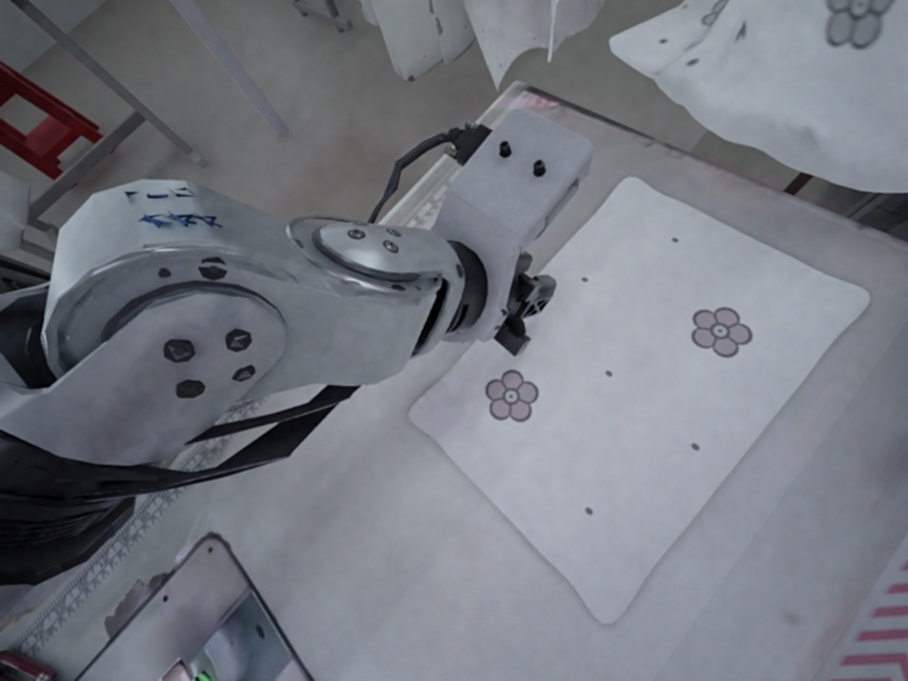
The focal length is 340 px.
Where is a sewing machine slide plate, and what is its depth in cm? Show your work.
Position in the image: (254, 653)
Endpoints: (213, 665), (274, 628)
Size in pixels = sqrt((274 - 213)^2 + (665 - 628)^2) = 71 px
True size ≈ 5.6 cm
Depth = focal length * true size / size in pixels = 340 * 5.6 / 71 = 26.8 cm
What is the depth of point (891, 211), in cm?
31.8
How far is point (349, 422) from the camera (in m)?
0.308
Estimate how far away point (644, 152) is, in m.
0.331
